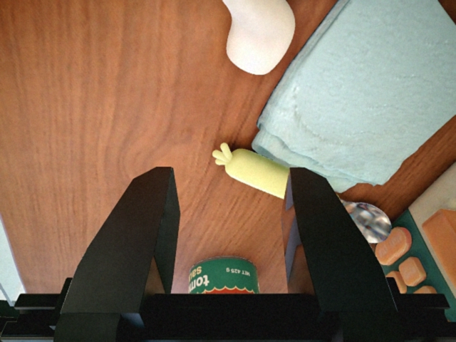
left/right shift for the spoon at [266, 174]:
2.3 centimetres right
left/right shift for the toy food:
1.3 centimetres right
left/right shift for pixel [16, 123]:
11.8 centimetres left
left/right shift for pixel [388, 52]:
7.6 centimetres right
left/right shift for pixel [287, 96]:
3.0 centimetres right
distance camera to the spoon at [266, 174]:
19.9 centimetres
